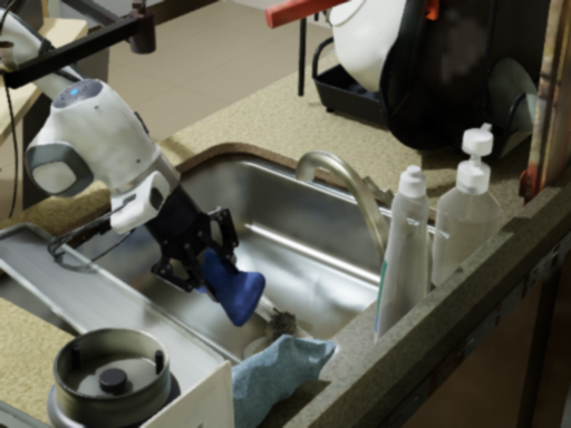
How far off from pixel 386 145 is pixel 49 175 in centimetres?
59.4

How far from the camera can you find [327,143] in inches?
67.25

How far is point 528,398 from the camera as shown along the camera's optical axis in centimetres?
179.5

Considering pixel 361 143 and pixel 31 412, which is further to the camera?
pixel 361 143

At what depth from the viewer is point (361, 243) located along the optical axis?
1636mm

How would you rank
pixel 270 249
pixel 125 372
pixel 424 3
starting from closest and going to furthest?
pixel 125 372 → pixel 424 3 → pixel 270 249

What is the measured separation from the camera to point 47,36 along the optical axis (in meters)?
2.39

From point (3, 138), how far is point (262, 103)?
51.7 centimetres

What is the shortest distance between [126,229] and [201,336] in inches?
7.28

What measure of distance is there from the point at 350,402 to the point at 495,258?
0.34 metres

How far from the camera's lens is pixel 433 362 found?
121.9 cm

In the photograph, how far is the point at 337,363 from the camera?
1.21 m

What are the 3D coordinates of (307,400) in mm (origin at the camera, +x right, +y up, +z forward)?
(24, -209, 1156)

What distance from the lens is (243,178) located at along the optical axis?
173.5cm

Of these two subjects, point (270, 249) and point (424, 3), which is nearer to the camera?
point (424, 3)

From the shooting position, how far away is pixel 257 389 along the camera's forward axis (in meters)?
1.09

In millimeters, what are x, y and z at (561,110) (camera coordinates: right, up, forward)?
(361, 135, 1350)
